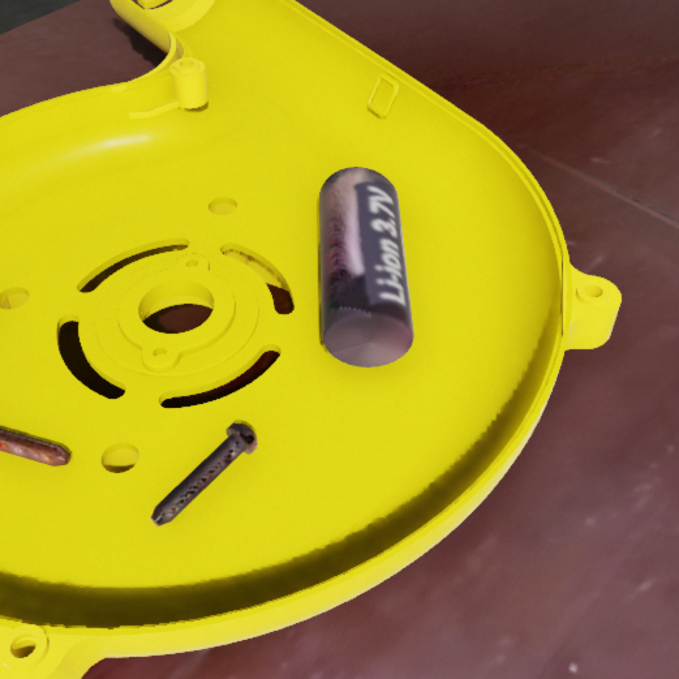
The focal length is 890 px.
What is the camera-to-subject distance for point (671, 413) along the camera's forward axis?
8.11 inches

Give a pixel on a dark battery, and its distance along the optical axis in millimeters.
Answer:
(377, 279), 178 millimeters

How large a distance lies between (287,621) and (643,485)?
96mm

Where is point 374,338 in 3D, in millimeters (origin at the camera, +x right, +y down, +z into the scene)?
(7, 0, 177)

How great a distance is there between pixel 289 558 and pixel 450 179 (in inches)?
4.27

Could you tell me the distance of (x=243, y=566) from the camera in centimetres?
15.4

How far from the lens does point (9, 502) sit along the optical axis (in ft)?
0.536

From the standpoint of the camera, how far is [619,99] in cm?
29.7

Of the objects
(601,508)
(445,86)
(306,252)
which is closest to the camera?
(601,508)

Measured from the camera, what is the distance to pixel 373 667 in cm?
16.6

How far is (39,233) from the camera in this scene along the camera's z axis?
0.706 ft

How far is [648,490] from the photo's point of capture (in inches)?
7.55

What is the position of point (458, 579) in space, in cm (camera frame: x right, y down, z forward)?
(2.4, 4.8, 17.8)

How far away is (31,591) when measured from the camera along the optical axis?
0.495ft

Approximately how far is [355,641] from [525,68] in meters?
0.218

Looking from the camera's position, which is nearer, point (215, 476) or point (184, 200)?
point (215, 476)

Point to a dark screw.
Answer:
[192,484]

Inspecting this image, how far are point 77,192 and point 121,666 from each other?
0.117m

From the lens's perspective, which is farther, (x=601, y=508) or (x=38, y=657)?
(x=601, y=508)
